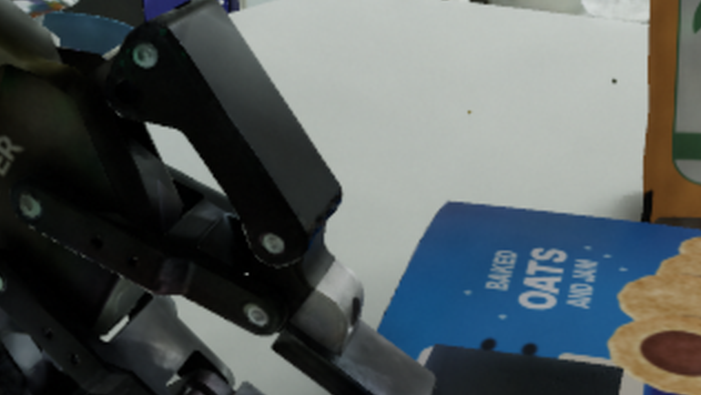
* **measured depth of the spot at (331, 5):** 31.7 inches.
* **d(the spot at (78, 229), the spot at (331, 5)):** 24.6 inches.
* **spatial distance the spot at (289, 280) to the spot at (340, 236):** 7.4 inches.
